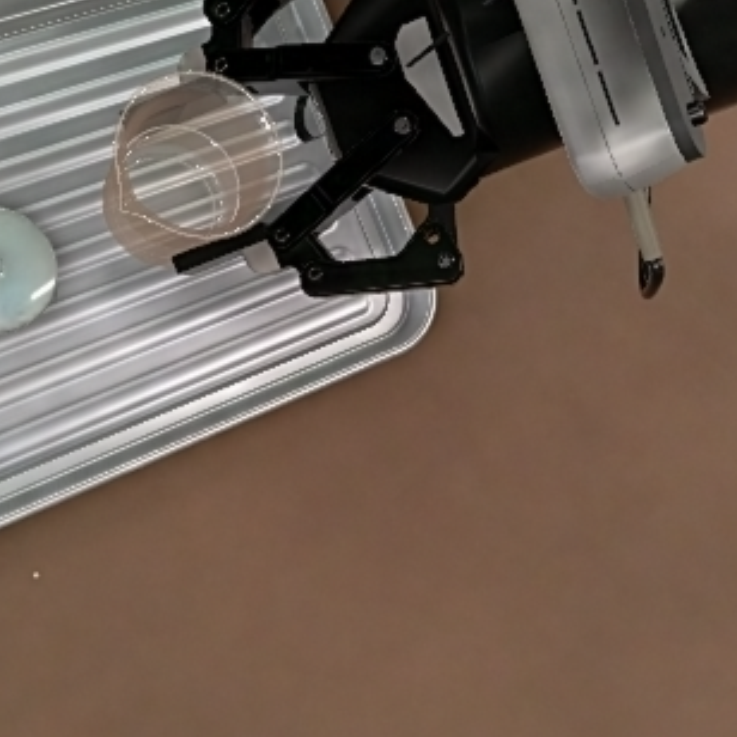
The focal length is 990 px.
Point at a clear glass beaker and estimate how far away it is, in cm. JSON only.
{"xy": [202, 137], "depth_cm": 38.6}
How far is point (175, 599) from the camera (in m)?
0.410
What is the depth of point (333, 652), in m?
0.429
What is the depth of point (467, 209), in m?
0.465
